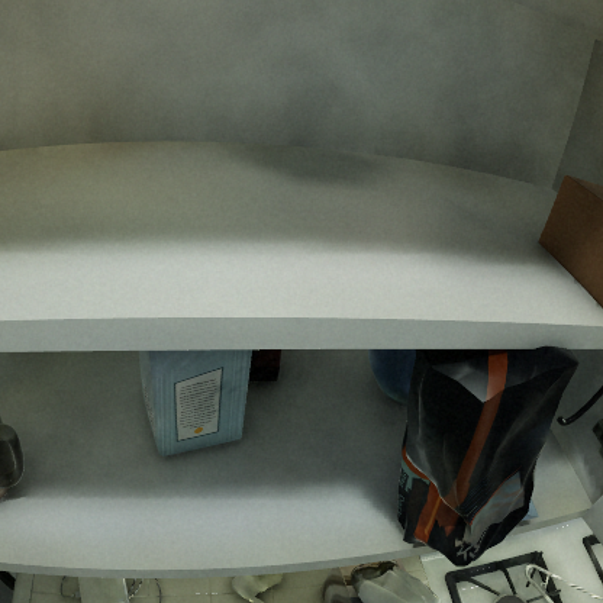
viewer distance to the crumpled translucent sheet located at (397, 599) - 57.6 cm
closer to camera (pixel (394, 181) vs pixel (561, 265)) - pixel (561, 265)
shallower of the black bag located at (454, 495) and pixel (160, 106) - the black bag located at (454, 495)
